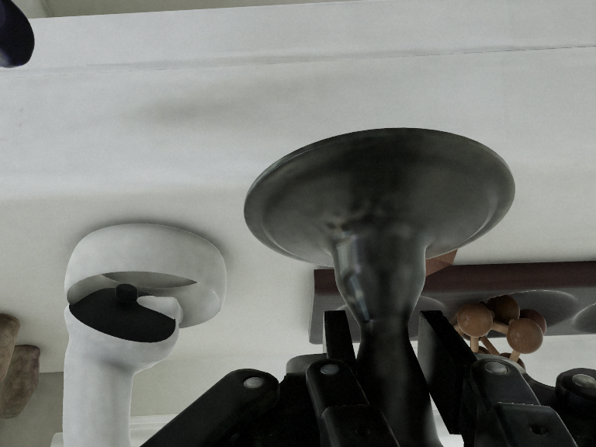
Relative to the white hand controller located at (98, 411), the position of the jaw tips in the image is higher.
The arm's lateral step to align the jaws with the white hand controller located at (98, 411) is 13.0 cm left.
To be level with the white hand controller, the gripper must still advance 7.3 cm.
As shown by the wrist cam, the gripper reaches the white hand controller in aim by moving down.
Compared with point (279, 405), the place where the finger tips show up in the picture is higher.
